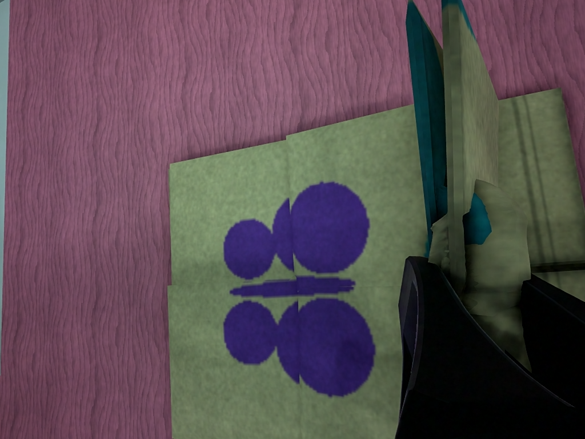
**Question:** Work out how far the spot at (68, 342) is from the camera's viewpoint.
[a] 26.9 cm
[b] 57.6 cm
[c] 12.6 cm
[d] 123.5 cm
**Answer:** [a]

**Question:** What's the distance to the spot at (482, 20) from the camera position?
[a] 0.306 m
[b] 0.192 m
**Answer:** [b]

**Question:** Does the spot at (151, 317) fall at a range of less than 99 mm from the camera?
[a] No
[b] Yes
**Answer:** [a]

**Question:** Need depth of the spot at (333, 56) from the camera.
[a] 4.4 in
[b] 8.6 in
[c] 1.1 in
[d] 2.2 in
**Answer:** [b]

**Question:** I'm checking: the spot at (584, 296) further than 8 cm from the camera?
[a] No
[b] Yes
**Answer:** [b]

